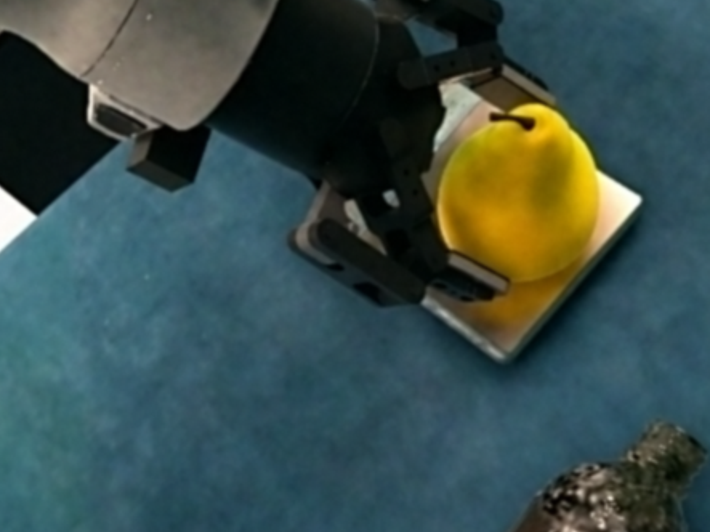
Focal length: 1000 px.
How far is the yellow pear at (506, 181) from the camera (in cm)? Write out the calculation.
True span: about 7.1 cm
Opposite edges: (453, 154), (594, 228)
Span in pixels = sqrt((594 - 453)^2 + (228 - 154)^2) = 159 px
Depth = focal length * true span / span in pixels = 1000 * 7.1 / 159 = 44.7 cm
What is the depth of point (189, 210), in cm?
57.1
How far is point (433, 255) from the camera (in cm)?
42.6
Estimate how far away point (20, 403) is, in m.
0.57
